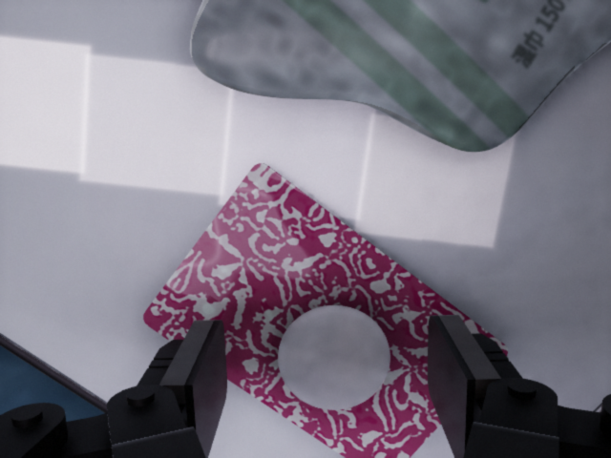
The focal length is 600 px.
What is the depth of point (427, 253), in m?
0.164
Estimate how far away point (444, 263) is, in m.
0.164
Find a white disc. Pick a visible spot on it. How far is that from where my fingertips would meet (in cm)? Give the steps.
Where the fingertips would meet: at (326, 358), depth ≈ 15.2 cm
White disc: at (351, 343), depth ≈ 15.4 cm
Forward = object depth - fingertip depth = 15.4 - 15.2 = 0.2 cm
Right of the fingertips ≈ 0.6 cm
Down from the fingertips ≈ -0.3 cm
Total distance = √(forward² + right² + down²) = √(0.2² + 0.6² + (-0.3)²) = 0.7 cm
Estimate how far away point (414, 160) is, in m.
0.158
